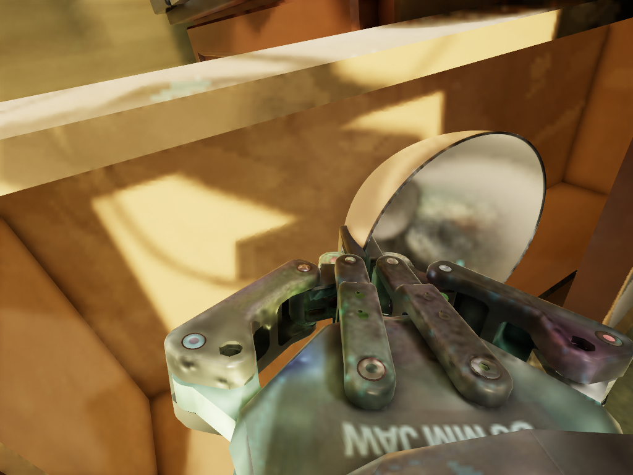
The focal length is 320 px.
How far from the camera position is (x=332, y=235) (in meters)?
0.24

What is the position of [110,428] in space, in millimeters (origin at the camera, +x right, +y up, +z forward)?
(-97, -90, 153)

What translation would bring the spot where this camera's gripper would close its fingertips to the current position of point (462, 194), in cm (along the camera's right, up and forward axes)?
(7.7, 3.0, 4.0)

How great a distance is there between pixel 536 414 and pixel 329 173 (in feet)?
0.55

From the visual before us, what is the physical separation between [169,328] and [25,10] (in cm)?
76.9

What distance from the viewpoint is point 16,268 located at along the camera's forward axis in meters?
0.13

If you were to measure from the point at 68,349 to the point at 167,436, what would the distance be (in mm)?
91

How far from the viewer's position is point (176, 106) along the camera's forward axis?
0.07 metres

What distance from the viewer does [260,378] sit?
0.22m

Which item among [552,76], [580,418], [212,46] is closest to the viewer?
[580,418]

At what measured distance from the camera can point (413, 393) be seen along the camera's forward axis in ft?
0.24

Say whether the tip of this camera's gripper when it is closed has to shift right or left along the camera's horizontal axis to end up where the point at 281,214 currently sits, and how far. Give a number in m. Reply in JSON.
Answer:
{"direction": "left", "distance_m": 0.041}

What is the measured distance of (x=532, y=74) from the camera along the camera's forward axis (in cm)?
26.8

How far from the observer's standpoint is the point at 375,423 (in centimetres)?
6.6

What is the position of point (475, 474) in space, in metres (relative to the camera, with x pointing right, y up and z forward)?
(0.017, -0.026, 0.035)

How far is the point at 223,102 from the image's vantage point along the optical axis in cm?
7.9

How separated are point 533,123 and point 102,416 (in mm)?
384

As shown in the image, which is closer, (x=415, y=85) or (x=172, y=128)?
(x=172, y=128)

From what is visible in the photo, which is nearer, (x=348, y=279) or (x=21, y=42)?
(x=348, y=279)

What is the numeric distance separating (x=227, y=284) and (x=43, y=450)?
118mm

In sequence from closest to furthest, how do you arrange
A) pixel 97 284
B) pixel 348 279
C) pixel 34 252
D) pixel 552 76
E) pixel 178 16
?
1. pixel 348 279
2. pixel 34 252
3. pixel 97 284
4. pixel 552 76
5. pixel 178 16

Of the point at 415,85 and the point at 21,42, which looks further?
the point at 21,42

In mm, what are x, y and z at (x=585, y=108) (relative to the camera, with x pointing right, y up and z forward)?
(275, 131, 330)

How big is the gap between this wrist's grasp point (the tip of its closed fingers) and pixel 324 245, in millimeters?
69

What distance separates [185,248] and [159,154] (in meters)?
0.06

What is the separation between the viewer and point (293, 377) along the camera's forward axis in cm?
7.5

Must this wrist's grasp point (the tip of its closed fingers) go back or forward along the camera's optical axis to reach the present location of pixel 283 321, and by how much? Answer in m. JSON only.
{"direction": "back", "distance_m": 0.047}
